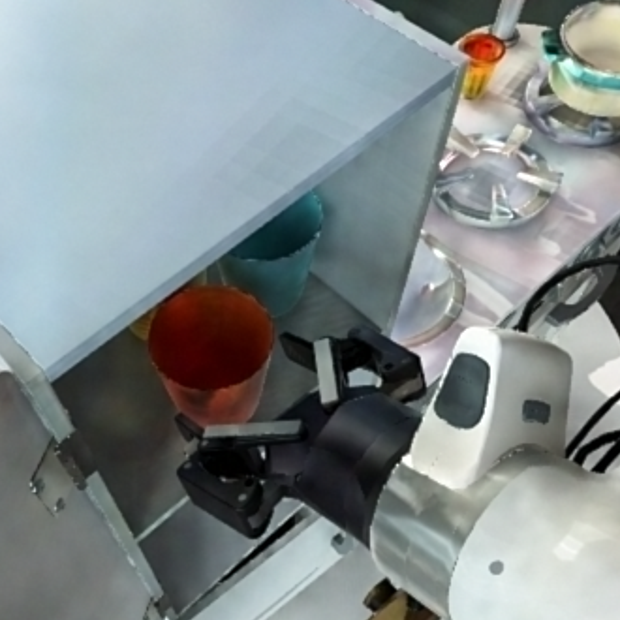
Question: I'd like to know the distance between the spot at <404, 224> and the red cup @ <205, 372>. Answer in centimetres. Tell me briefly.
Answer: Roughly 17.1cm in a straight line.

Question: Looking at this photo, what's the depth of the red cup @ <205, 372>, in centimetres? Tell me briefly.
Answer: Maybe 51.0cm.

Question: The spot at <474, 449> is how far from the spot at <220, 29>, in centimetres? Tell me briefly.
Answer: Roughly 23.9cm in a straight line.

